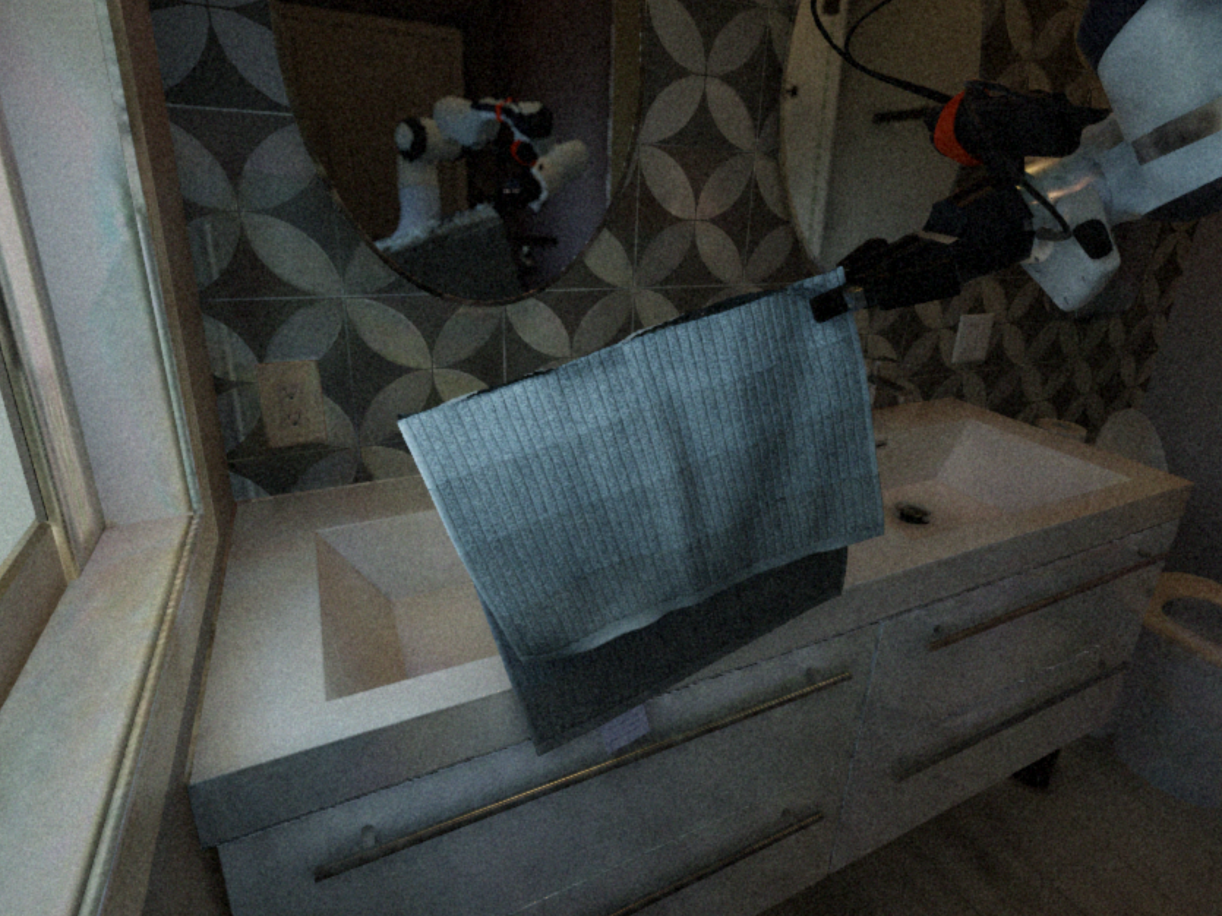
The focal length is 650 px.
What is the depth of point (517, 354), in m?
1.047
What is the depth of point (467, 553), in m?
0.525
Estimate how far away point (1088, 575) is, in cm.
108.7
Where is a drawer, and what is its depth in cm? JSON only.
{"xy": [731, 757], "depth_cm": 80.7}
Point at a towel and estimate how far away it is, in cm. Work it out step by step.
Position in the image: (697, 550)
Edges: (477, 593), (876, 452)
Span in the image = √((876 - 477)² + (593 - 452)²) = 423 px
Physical span ≈ 37.4 cm
Depth = focal length · physical span / span in the image = 650 · 37.4 / 423 = 57.5 cm
